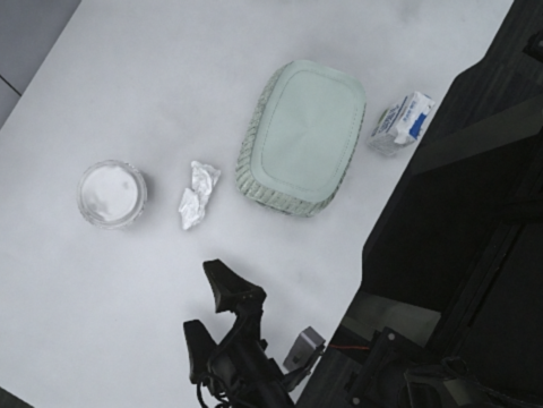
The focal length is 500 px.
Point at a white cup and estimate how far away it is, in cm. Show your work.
Position in the image: (104, 197)
Endpoints: (75, 194), (147, 194)
Size in the image = 147 - 75 = 72 px
Real size ≈ 9.2 cm
Distance = focal length * real size / size in the image = 500 * 9.2 / 72 = 63.9 cm
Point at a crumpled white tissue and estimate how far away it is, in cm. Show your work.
Position in the image: (204, 179)
Endpoints: (187, 228), (206, 164)
Size in the image = sqrt((206 - 187)^2 + (228 - 164)^2) = 67 px
Real size ≈ 10.0 cm
Distance = focal length * real size / size in the image = 500 * 10.0 / 67 = 74.6 cm
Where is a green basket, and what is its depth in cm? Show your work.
Position in the image: (320, 102)
Endpoints: (274, 211), (327, 66)
Size in the image = sqrt((327 - 274)^2 + (211 - 66)^2) = 154 px
Real size ≈ 21.4 cm
Distance = focal length * real size / size in the image = 500 * 21.4 / 154 = 69.5 cm
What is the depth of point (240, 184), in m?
0.727
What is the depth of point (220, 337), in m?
0.752
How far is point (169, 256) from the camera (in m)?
0.762
